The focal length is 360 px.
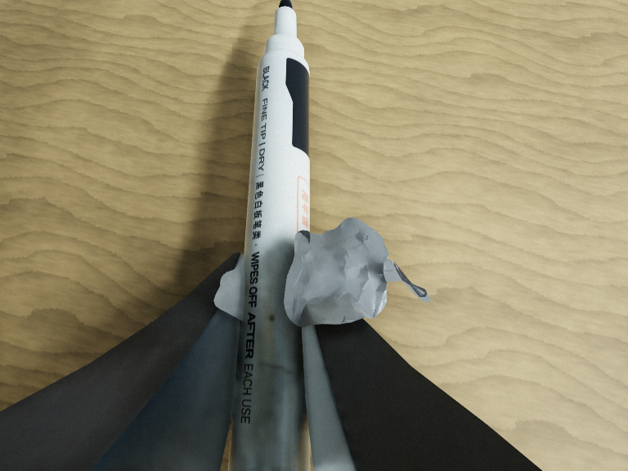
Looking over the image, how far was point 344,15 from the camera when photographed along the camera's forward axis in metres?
0.133

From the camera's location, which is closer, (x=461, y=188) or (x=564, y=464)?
(x=564, y=464)

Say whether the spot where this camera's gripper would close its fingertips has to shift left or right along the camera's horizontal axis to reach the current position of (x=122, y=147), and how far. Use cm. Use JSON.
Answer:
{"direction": "left", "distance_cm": 5.2}

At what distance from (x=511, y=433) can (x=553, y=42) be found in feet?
0.430

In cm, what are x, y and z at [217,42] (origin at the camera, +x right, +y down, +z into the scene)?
(-3.5, -6.9, 12.8)

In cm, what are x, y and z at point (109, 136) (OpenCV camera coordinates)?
(-6.5, -3.2, 11.4)

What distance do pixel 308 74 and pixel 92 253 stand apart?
78 millimetres

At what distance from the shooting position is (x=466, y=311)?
9.6 centimetres

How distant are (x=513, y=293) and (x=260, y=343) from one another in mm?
71

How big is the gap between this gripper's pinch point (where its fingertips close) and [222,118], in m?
0.061

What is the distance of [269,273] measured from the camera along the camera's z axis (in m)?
0.073

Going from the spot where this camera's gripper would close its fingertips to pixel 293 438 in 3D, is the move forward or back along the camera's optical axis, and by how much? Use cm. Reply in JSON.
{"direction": "back", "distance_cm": 2.1}

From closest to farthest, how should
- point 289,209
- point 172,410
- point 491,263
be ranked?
point 172,410, point 289,209, point 491,263

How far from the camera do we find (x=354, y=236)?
0.231 feet

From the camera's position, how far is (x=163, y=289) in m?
0.097

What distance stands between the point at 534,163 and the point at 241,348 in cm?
10.3

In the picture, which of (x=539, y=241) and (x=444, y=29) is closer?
(x=539, y=241)

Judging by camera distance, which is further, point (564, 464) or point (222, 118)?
point (222, 118)

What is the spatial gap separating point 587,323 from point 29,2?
0.705ft

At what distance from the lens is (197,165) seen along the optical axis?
111 mm

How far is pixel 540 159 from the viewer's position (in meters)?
0.112

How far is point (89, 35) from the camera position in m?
0.129

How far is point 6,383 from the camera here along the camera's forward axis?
89mm

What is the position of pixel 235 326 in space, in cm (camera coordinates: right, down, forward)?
(-1.5, 1.8, 7.1)

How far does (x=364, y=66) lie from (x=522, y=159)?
0.061 metres

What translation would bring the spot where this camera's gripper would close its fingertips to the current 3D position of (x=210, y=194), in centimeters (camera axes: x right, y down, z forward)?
(-2.3, -2.2, 2.2)

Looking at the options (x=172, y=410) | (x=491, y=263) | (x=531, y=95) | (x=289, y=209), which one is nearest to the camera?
(x=172, y=410)
